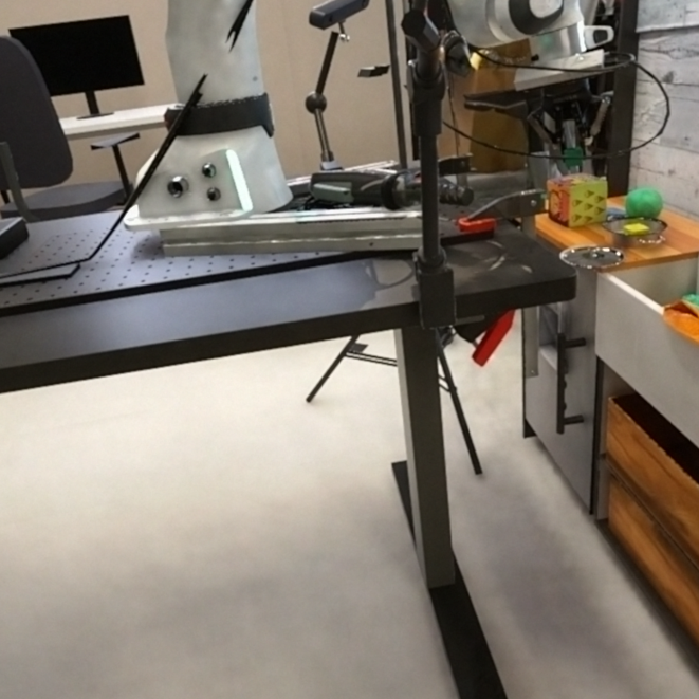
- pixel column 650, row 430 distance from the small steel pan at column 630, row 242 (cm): 33.3
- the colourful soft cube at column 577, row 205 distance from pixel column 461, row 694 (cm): 82.1
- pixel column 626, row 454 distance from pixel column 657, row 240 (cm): 35.0
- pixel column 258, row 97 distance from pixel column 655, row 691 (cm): 102.2
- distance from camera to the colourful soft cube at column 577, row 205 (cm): 108.2
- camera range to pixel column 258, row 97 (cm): 71.0
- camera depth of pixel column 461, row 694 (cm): 95.5
